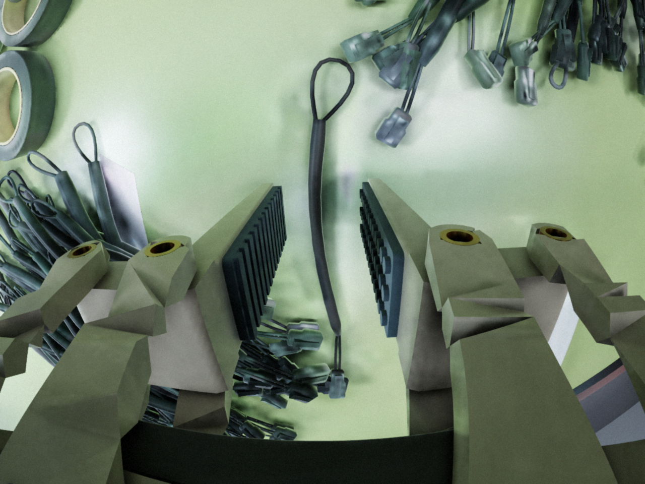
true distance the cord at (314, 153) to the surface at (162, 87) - 72 millimetres
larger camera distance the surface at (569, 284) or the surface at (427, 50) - The surface at (427, 50)
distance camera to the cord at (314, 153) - 113 millimetres
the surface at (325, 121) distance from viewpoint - 111 millimetres
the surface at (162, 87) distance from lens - 107 millimetres
